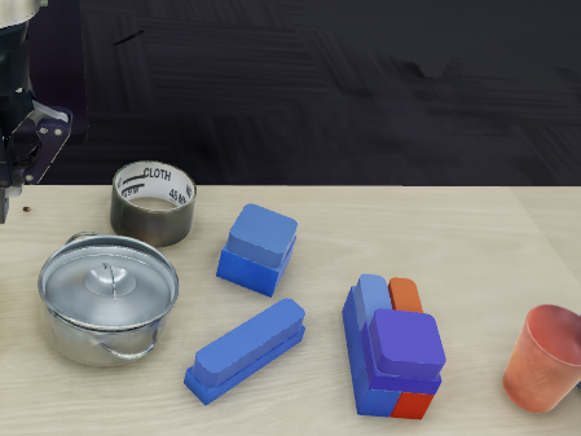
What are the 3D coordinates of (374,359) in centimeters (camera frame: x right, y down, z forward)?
(7.5, 12.4, 69.2)

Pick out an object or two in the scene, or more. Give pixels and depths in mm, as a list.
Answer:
- pot lid [87, 286]: 679 mm

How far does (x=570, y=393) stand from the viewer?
795 mm

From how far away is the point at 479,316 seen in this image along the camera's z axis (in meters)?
0.85

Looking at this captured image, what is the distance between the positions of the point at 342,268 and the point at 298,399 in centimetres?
18.9

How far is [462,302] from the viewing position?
0.86 m

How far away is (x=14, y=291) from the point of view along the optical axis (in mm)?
736

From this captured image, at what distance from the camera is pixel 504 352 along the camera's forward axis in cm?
81.9

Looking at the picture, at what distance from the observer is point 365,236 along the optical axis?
912 mm

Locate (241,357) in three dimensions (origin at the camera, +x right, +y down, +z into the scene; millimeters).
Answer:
(-43, 121, 687)

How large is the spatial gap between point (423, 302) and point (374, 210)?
15.1 cm

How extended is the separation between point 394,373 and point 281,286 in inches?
7.10

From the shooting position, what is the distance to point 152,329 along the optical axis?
681 millimetres

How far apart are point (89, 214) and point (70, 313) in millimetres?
203

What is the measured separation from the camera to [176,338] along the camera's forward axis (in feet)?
2.42
